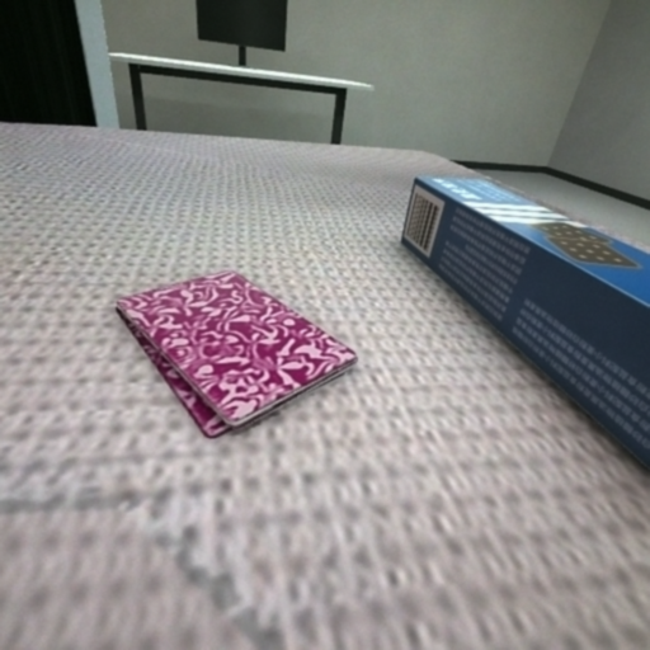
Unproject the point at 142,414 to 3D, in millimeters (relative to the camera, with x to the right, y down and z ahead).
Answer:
(-57, 28, 125)

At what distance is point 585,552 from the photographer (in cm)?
10.3

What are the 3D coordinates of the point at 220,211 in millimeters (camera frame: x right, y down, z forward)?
(-76, -83, 293)

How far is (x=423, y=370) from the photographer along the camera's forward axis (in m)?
0.160

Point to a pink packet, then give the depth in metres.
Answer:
[241,324], 0.161 metres

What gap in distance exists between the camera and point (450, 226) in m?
0.220

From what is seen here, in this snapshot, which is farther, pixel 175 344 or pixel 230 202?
pixel 230 202

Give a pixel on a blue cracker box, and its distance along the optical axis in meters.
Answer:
(547, 315), 0.158 meters

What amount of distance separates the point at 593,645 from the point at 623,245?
152mm

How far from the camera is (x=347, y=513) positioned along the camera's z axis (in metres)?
0.105

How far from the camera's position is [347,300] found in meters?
0.201

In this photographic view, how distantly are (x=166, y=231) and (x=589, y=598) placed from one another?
25.5 cm

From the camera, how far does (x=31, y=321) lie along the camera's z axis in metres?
0.158

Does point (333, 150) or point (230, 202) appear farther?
point (333, 150)

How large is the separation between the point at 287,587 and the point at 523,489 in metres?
0.073

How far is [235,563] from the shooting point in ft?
0.300

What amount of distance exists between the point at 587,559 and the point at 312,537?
0.229 feet

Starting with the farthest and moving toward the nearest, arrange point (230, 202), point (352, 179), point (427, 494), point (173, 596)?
1. point (352, 179)
2. point (230, 202)
3. point (427, 494)
4. point (173, 596)

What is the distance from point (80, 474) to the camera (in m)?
0.106
